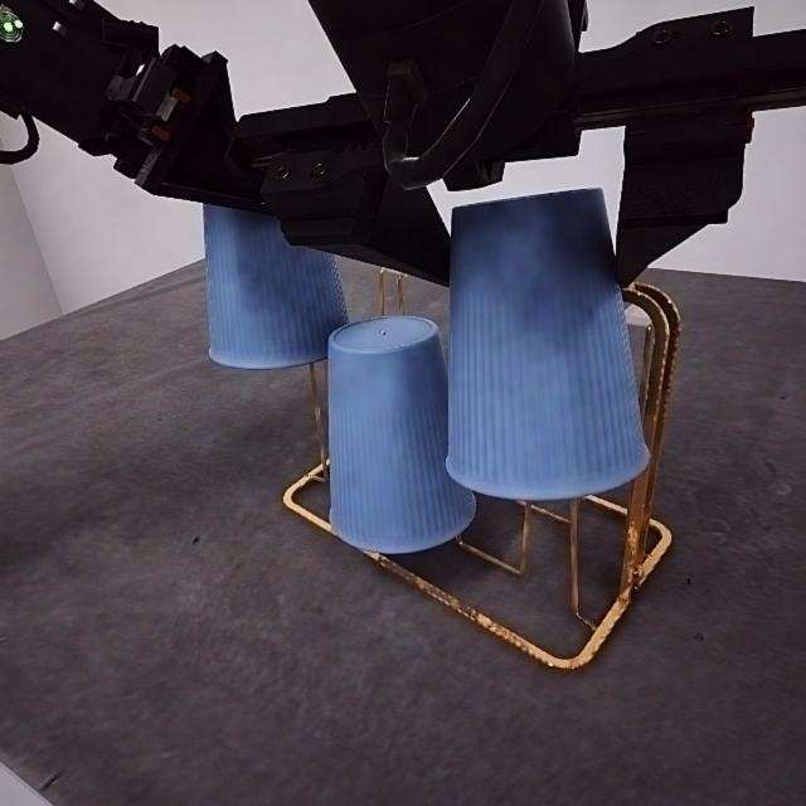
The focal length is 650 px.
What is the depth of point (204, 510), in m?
0.450
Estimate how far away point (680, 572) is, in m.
0.368
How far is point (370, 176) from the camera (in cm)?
21.6
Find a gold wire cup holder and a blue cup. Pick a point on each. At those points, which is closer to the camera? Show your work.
Gold wire cup holder: at (658, 306), depth ~ 26.8 cm
Blue cup: at (529, 353), depth ~ 23.0 cm
Comparison: 23.0 < 26.8
Answer: blue cup
